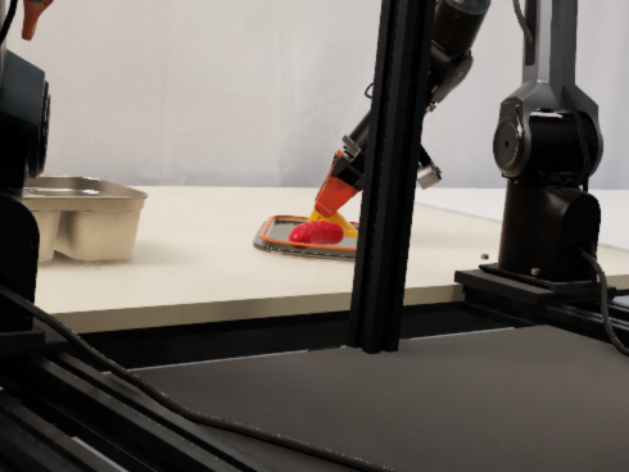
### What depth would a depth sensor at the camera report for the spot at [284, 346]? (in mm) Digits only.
1126

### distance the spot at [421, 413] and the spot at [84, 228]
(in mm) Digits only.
446

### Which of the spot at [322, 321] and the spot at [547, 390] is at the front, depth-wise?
spot at [547, 390]

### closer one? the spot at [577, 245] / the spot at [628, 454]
spot at [628, 454]

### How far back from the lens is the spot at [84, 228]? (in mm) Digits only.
1062

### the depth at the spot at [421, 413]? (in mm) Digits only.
743

